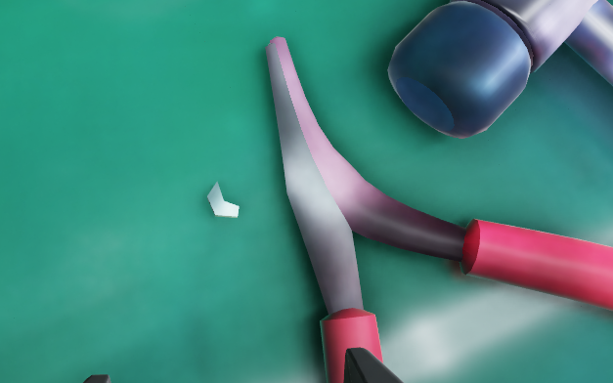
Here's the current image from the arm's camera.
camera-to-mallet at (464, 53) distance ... 16.2 centimeters
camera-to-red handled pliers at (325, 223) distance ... 17.2 centimeters
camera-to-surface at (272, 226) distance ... 18.0 centimeters
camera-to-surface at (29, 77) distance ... 17.7 centimeters
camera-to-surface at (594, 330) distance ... 18.8 centimeters
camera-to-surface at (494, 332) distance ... 18.4 centimeters
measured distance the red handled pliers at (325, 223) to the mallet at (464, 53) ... 4.9 centimeters
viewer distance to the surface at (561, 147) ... 19.4 centimeters
